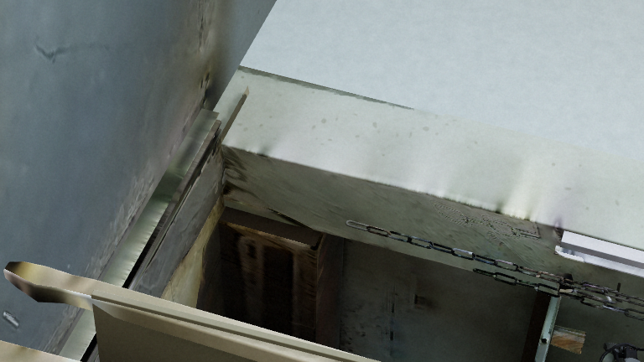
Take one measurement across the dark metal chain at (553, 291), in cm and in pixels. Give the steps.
Physical size ≈ 31.3 cm
Opposite edges: (473, 269), (628, 312)
Apparent size = sqrt((628 - 473)^2 + (312 - 269)^2) = 161 px
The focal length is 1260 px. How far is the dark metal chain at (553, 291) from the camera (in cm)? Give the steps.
Distance from the camera = focal length * physical size / apparent size = 1260 * 31.3 / 161 = 245.0 cm
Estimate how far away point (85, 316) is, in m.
2.216
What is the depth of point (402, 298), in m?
3.028
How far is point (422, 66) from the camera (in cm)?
273.7
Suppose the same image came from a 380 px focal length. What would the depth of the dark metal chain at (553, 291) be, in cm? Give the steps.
Distance from the camera = focal length * physical size / apparent size = 380 * 31.3 / 161 = 73.9 cm
